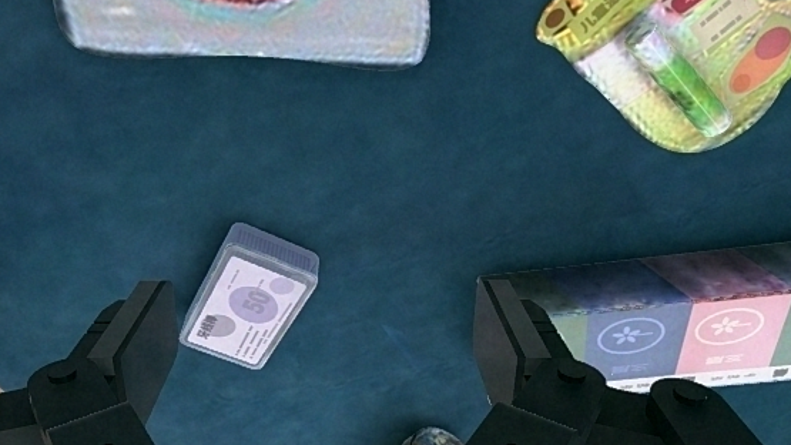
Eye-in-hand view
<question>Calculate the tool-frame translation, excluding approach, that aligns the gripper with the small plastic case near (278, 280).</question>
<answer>The in-plane displacement from the gripper axis to the small plastic case near (278, 280) amounts to 3.4 cm left and 8.3 cm down.</answer>
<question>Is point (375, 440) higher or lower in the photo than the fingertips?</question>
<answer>In the photo, point (375, 440) appears lower than the fingertips.</answer>
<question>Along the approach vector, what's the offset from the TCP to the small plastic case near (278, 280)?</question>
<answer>In the gripper's forward direction, the gap from the tips to the small plastic case near (278, 280) measures 18.3 cm.</answer>
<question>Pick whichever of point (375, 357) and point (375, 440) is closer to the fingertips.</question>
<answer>Out of point (375, 357) and point (375, 440), the TCP is closer to point (375, 357).</answer>
